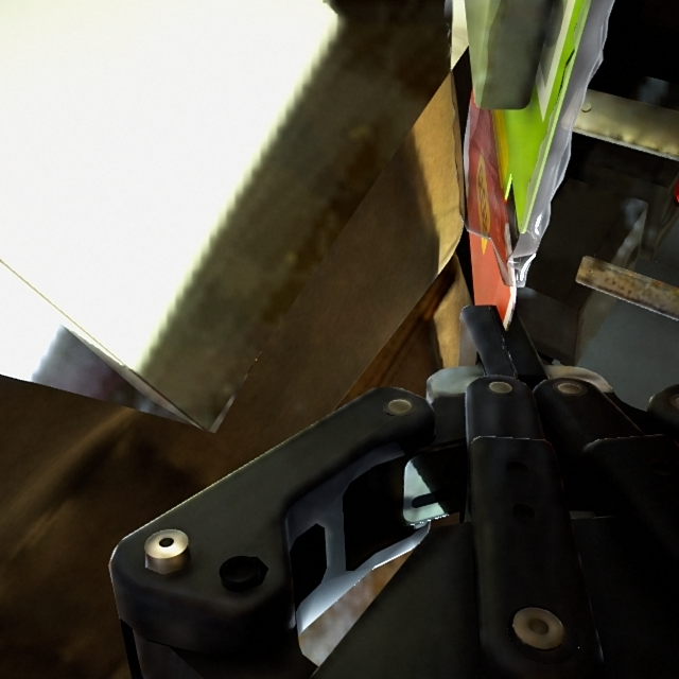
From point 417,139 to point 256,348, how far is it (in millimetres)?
181

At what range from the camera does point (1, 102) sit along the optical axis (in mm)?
102

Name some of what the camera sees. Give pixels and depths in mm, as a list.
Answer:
- red green packet [517,68]: 105 mm

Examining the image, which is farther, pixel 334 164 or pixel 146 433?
pixel 146 433

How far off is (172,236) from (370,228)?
194 millimetres

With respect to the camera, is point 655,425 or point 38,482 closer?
point 655,425

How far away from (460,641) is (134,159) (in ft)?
0.322

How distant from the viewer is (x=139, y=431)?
276mm

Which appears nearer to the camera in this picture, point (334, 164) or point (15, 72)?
point (15, 72)

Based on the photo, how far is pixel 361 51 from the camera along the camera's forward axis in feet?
0.565

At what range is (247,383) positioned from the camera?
297mm

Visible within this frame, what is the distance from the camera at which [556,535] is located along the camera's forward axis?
0.082 m

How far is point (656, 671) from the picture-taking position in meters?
0.073

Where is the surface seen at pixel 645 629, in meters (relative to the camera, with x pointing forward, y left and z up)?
(0.078, -0.034, -0.033)

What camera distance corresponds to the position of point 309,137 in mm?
170

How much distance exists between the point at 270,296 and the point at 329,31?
0.221 feet

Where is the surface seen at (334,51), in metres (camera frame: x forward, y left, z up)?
(0.163, 0.001, 0.068)

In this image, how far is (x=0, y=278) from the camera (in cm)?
12.2
